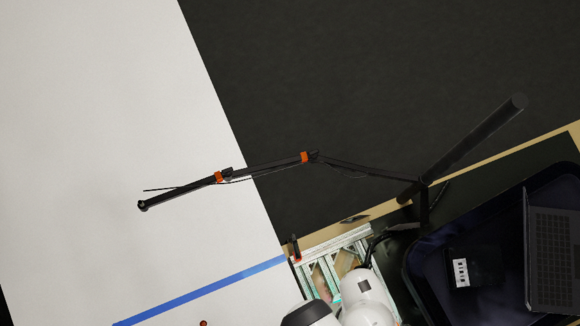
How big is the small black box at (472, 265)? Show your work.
Physical span ≈ 16.3 cm
Opposite edges: (444, 269), (502, 261)
Apparent span = sqrt((502 - 444)^2 + (269 - 261)^2) = 59 px
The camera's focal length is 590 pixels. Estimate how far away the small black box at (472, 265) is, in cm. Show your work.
Distance = focal length * physical span / apparent span = 590 * 16.3 / 59 = 163.0 cm
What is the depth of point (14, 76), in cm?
179.5
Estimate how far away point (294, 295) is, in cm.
175.4
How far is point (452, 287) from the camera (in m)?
1.613
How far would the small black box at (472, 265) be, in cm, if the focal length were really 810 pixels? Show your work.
Distance = focal length * physical span / apparent span = 810 * 16.3 / 59 = 223.8 cm
